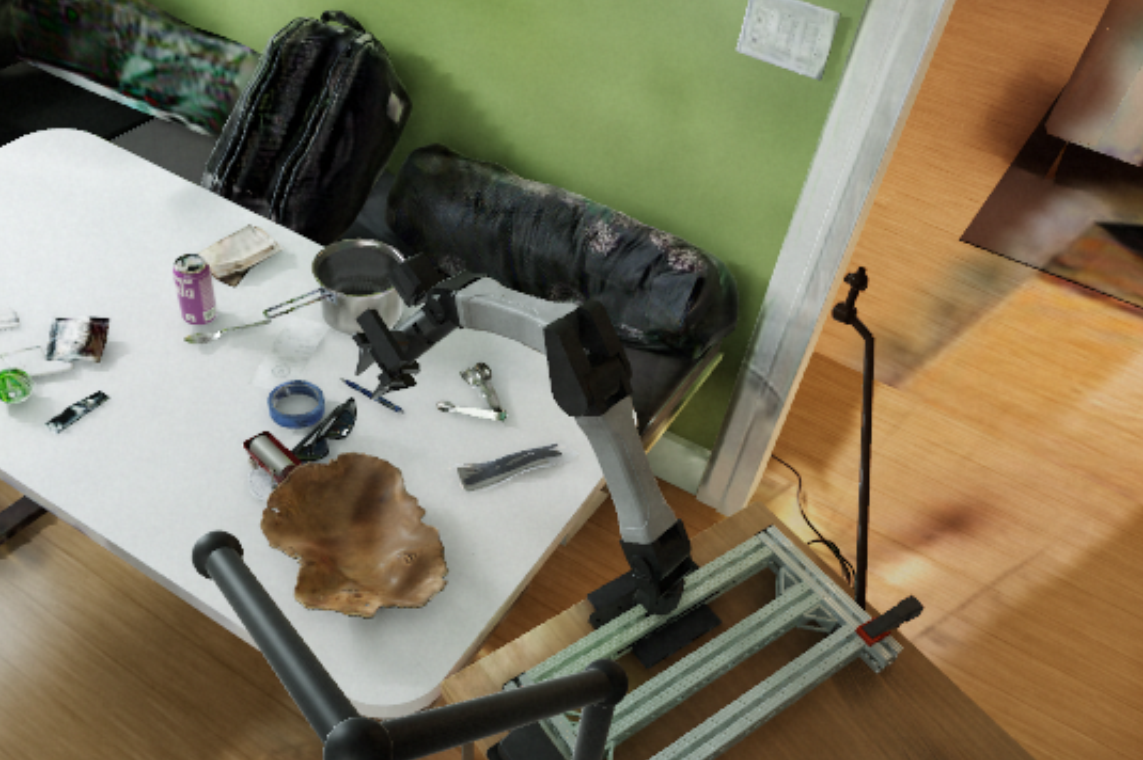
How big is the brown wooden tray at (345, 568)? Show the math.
Real size ~ 20.7 cm
Edges: (299, 566), (420, 505)
Size in pixels = sqrt((420 - 299)**2 + (566 - 505)**2) = 136 px
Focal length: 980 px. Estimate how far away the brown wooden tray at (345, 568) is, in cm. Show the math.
Depth = focal length * real size / size in pixels = 980 * 20.7 / 136 = 149.2 cm
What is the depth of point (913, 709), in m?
1.356
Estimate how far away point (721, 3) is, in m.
1.851
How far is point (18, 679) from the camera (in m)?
2.090
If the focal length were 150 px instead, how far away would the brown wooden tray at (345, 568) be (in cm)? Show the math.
Depth = focal length * real size / size in pixels = 150 * 20.7 / 136 = 22.8 cm
